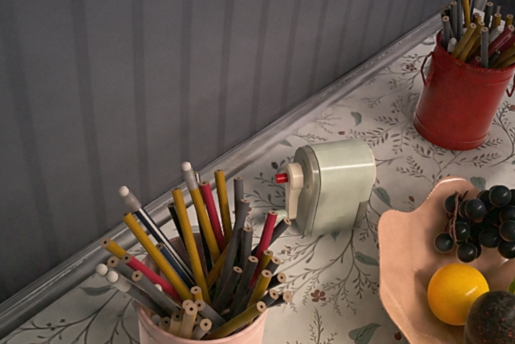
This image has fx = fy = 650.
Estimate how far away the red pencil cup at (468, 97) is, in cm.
74.1
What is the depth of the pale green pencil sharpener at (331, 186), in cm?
62.1
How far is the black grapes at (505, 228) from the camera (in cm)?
56.9
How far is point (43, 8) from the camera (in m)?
0.454
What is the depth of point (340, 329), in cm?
57.2
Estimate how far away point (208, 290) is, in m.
0.492
